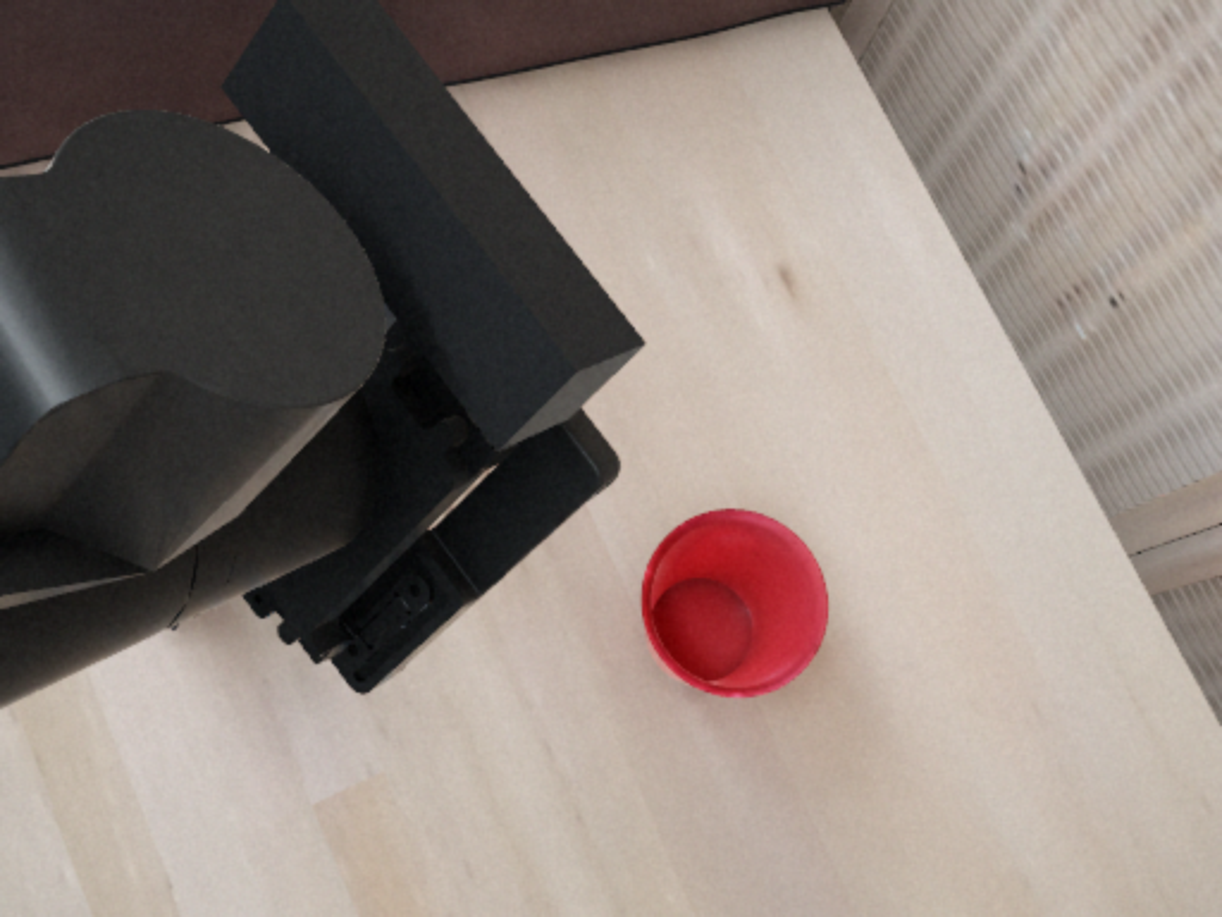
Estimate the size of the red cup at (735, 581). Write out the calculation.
Physical size: about 7.6 cm
Endpoints: (735, 509), (735, 696)
Size in pixels = 696 - 509 = 187 px
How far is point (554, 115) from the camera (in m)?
0.727
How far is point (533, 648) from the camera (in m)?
0.658
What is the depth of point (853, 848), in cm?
65.2
